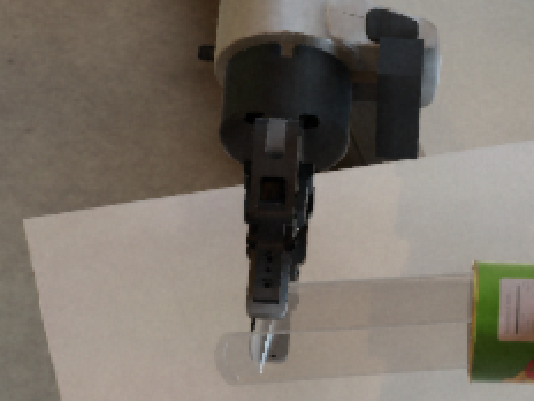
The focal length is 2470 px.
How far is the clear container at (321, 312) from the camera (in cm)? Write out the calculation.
Real size ≈ 13.5 cm
Edge pixels: (221, 337), (471, 318)
Size in the image = √((471 - 221)² + (337 - 318)²) = 251 px
Depth = focal length × real size / size in the image = 2470 × 13.5 / 251 = 132.8 cm
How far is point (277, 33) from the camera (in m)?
1.40
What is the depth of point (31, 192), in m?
2.67
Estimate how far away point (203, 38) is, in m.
2.84
